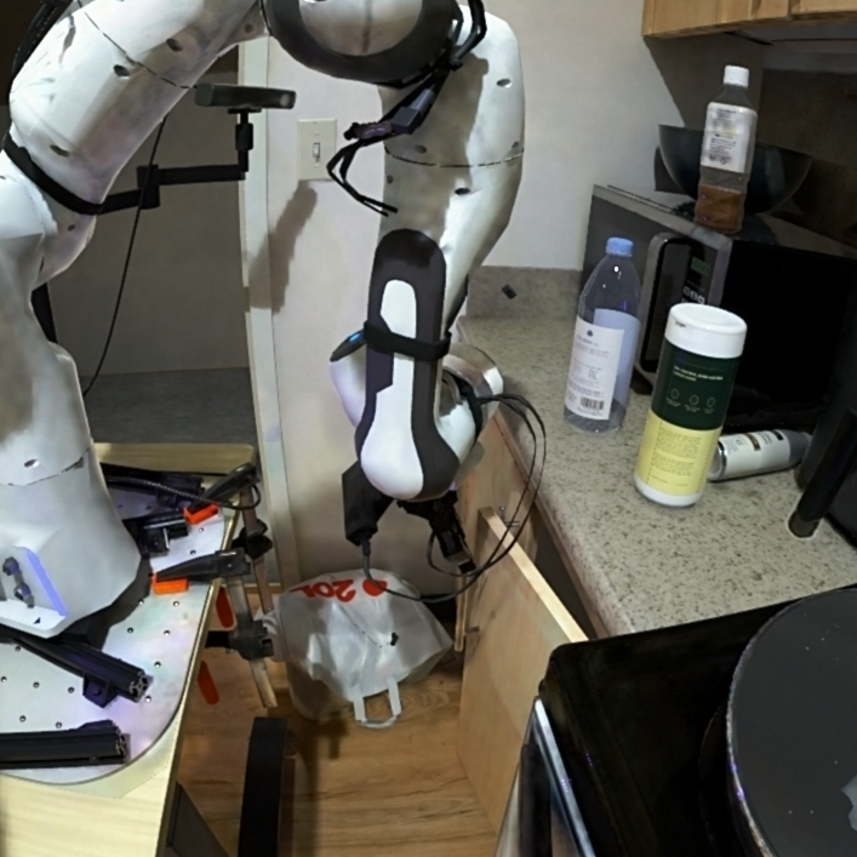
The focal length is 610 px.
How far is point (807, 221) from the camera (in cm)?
98.2
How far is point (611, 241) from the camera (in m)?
0.69
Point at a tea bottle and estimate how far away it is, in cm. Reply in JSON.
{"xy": [725, 119], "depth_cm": 62.8}
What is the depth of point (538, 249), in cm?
114.6
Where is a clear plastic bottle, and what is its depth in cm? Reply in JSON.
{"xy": [612, 319], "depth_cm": 70.5}
